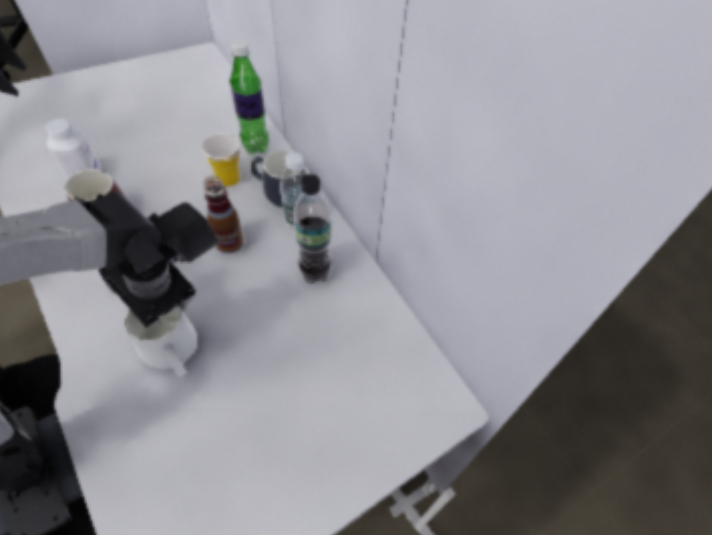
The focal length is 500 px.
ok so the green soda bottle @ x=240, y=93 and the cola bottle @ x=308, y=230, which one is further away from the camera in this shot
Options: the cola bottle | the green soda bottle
the green soda bottle
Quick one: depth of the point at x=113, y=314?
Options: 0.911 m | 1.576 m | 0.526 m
0.911 m
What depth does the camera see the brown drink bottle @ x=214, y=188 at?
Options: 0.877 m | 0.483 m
0.877 m
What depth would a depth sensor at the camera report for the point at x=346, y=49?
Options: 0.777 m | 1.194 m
0.777 m
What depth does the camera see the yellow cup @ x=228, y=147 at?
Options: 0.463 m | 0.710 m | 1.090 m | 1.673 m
1.090 m
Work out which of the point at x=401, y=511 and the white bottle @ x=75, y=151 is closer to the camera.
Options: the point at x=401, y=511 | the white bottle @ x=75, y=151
the white bottle @ x=75, y=151
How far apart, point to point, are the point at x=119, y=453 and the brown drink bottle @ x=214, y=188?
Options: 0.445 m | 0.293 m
0.445 m
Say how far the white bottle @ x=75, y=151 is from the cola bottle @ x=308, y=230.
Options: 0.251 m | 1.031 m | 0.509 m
0.509 m
